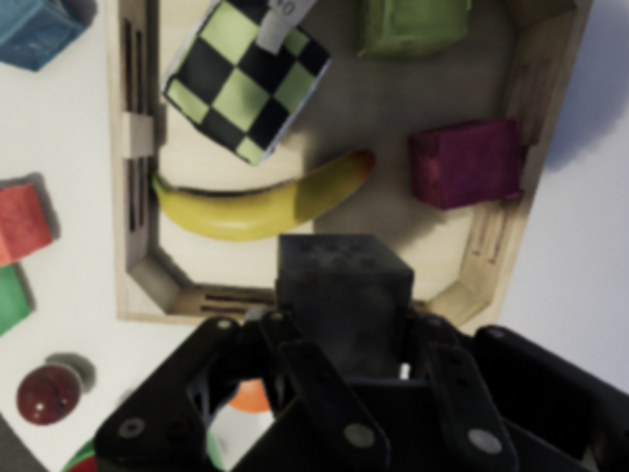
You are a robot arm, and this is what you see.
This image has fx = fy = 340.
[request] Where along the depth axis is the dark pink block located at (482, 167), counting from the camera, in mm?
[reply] 254 millimeters
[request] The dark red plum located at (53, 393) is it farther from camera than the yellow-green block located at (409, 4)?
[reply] Yes
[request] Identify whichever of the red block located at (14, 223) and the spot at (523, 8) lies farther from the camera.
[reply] The spot at (523, 8)
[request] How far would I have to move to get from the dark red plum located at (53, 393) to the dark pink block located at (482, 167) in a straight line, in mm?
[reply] 388 millimeters
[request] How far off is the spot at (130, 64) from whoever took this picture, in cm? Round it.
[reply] 22 centimeters
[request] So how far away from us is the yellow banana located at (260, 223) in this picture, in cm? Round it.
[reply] 25 centimeters
